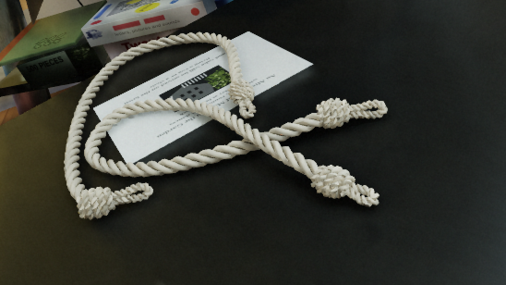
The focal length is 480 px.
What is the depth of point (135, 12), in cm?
92.4
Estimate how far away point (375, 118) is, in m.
0.340
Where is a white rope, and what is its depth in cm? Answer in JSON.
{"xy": [337, 176], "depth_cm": 28.0}
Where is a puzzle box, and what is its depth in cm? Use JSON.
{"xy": [54, 61], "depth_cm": 97.3}
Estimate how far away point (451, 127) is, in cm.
31.2
